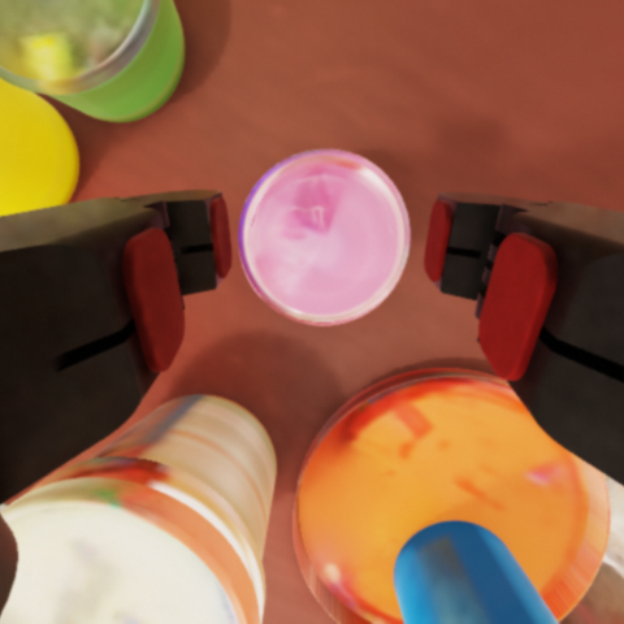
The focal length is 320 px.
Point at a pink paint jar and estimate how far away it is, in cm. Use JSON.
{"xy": [325, 230], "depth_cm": 19.0}
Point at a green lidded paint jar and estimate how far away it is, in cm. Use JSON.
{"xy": [151, 70], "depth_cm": 19.4}
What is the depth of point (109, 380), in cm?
6.5
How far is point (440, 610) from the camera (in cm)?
19.8
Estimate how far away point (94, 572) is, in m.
0.132
